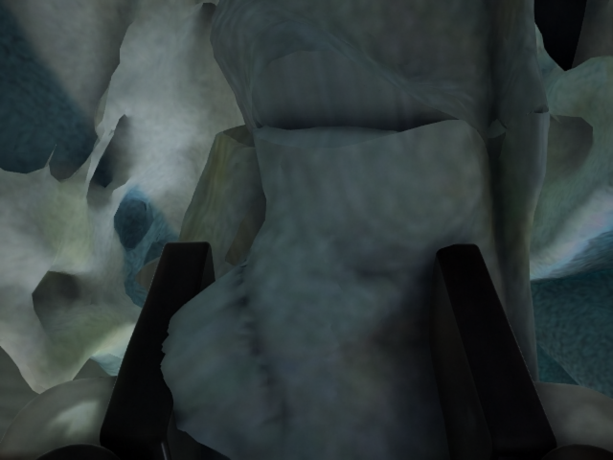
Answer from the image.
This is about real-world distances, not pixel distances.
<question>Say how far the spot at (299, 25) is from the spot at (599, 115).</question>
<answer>Around 9.3 centimeters, point to point.</answer>
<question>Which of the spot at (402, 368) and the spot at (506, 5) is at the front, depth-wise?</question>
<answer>The spot at (402, 368) is closest.</answer>
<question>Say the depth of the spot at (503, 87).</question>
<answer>It's 10.1 centimeters away.</answer>
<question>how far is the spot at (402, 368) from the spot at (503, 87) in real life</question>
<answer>I get 5.5 centimeters.</answer>
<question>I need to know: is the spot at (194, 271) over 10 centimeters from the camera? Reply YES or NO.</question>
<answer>NO.</answer>
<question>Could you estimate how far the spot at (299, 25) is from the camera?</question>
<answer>It's roughly 8.8 centimeters from the lens.</answer>
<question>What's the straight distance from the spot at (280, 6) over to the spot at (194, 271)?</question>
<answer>They're about 5.0 centimeters apart.</answer>
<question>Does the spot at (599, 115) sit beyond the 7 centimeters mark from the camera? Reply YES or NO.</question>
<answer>YES.</answer>
